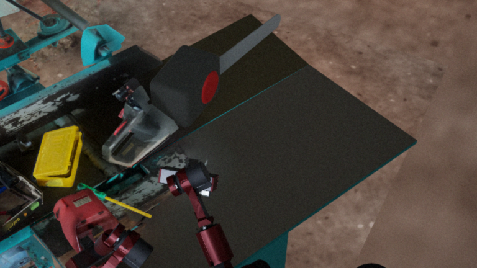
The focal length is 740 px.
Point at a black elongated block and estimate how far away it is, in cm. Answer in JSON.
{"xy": [5, 178], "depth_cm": 220.9}
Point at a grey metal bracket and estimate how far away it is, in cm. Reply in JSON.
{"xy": [20, 136], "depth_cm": 230.3}
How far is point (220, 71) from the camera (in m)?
2.57
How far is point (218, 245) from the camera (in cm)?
190.6
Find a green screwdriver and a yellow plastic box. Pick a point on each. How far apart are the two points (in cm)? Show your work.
Green screwdriver: at (99, 195), depth ≈ 220.3 cm
Yellow plastic box: at (59, 171), depth ≈ 221.2 cm
Difference in the image plane ≈ 14.2 cm
Depth difference = 221.2 - 220.3 = 0.9 cm
Distance = √(difference in the image plane² + depth difference²) = √(14.2² + 0.9²) = 14.2 cm
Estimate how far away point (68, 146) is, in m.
2.28
